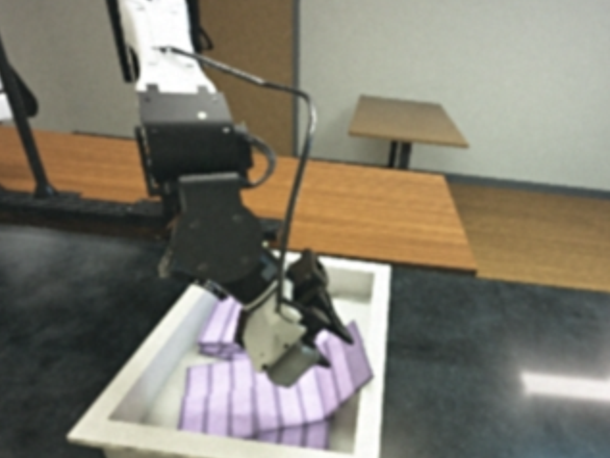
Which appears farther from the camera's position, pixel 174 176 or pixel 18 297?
pixel 18 297

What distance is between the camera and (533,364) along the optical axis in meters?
0.507

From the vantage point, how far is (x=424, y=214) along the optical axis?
99.7cm

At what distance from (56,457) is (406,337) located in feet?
1.431

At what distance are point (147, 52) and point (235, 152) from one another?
0.428 feet

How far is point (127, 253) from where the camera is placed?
77.2 cm

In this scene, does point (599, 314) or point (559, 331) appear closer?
point (559, 331)

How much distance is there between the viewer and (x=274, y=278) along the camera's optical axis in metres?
0.353

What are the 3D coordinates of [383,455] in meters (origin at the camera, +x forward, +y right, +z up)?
(0.394, 0.088, -0.249)

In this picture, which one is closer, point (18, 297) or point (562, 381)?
point (562, 381)

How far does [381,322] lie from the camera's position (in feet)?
1.660

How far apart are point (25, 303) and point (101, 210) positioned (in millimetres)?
270

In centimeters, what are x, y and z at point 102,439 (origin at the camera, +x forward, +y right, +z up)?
(36.3, -17.9, -19.3)

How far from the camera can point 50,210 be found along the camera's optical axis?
87.2 centimetres

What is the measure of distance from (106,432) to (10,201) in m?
0.705

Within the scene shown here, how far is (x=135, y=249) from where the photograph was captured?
785 mm

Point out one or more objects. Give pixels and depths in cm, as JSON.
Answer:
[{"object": "tub", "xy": [141, 437], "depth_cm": 36.3}]

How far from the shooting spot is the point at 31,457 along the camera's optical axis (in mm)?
412
